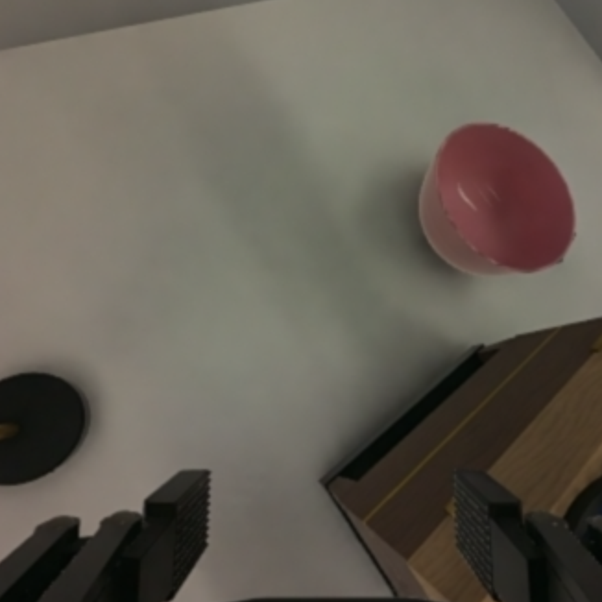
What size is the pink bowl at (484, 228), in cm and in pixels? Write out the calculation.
Actual span ~ 14.9 cm
Opposite edges: (419, 199), (571, 199)
Span in the image = 571 - 419 = 152 px
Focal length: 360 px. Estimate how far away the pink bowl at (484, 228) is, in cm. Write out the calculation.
Depth = focal length * actual span / span in the image = 360 * 14.9 / 152 = 35.3 cm
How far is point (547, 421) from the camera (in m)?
0.168
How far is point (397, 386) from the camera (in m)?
0.328
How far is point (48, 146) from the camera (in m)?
0.299
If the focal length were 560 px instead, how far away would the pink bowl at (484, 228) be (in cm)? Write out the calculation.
Depth = focal length * actual span / span in the image = 560 * 14.9 / 152 = 54.9 cm
